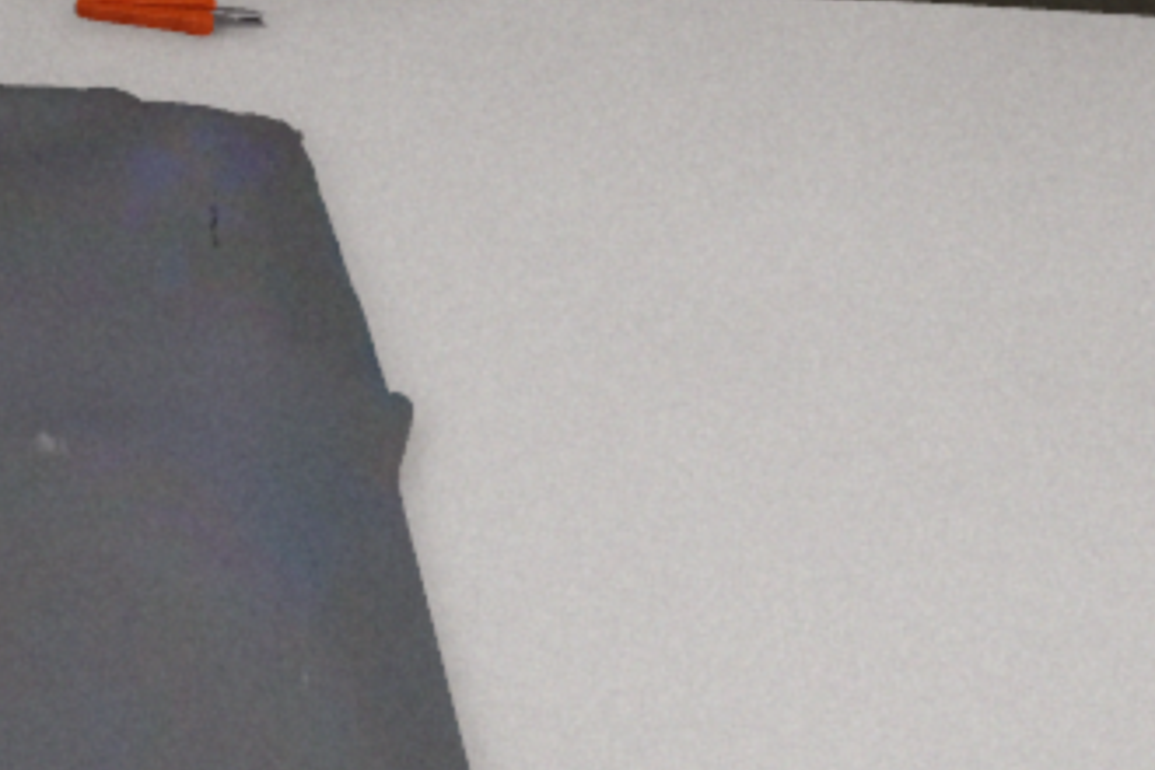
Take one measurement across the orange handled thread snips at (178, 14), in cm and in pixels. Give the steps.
Physical size ≈ 10.0 cm
Opposite edges: (77, 14), (266, 14)
Apparent size = 266 - 77 = 189 px
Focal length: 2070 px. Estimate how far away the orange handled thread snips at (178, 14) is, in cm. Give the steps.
Distance = focal length × physical size / apparent size = 2070 × 10.0 / 189 = 109.5 cm
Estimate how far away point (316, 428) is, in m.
0.855
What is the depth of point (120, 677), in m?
0.715
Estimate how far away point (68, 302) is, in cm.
85.2
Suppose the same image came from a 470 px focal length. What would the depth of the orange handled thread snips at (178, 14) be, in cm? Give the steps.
Distance = focal length × physical size / apparent size = 470 × 10.0 / 189 = 24.9 cm
